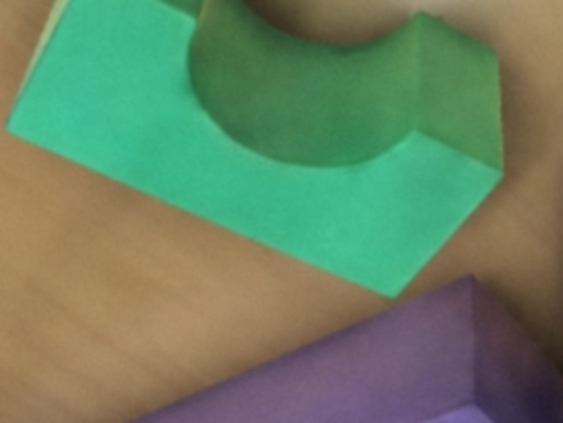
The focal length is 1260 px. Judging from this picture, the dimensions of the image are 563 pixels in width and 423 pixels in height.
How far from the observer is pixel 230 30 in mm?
228

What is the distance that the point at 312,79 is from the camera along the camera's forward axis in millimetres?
233

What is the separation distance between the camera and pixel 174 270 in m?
0.288

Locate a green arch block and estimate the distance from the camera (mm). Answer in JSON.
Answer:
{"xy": [147, 103], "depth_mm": 209}

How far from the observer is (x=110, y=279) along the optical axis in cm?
29.2

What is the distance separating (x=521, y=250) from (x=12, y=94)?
0.361 ft

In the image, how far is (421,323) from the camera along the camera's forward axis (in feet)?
0.914

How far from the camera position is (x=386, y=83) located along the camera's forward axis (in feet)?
0.743

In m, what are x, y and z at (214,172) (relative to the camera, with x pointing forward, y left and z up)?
(0.217, 0.011, 0.007)

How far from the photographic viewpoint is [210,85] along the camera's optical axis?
0.214 meters

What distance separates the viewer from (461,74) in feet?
0.741

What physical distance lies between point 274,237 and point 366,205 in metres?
0.018

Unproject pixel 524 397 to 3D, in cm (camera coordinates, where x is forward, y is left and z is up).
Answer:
(27.4, -5.4, -4.1)
